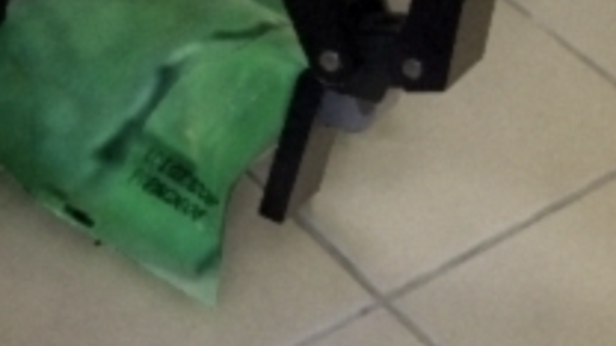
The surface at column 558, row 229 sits 15.4 inches from the camera.
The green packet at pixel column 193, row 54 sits 15.2 inches from the camera.
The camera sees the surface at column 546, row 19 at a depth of 18.0 inches.
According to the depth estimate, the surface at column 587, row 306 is 14.7 inches from the camera.
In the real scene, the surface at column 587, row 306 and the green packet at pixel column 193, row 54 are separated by 4.5 inches, point to point.
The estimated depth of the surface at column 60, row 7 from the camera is 15.7 inches.
